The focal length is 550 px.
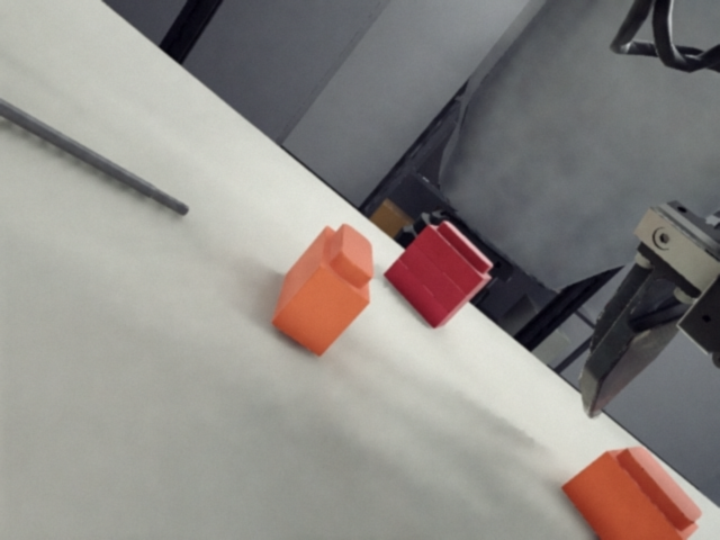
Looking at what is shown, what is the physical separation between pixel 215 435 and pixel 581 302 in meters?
1.217

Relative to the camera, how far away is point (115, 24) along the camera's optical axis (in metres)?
0.246

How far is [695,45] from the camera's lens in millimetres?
321

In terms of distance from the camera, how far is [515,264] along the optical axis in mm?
430

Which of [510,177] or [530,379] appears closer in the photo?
[530,379]

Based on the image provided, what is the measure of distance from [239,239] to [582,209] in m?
0.299

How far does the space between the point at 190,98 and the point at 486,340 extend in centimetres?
17.4

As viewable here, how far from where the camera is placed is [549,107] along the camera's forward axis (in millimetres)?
364

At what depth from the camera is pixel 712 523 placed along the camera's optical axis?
0.293 meters

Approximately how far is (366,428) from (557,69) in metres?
0.305

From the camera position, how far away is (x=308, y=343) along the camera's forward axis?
139 millimetres

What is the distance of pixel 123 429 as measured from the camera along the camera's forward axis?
0.084 meters

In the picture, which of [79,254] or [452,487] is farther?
[452,487]

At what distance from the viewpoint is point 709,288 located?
0.122 meters

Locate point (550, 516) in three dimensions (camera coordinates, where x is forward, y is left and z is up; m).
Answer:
(0.163, -0.056, -0.073)

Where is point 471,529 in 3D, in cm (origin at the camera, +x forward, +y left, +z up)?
(12.9, -2.6, -6.0)
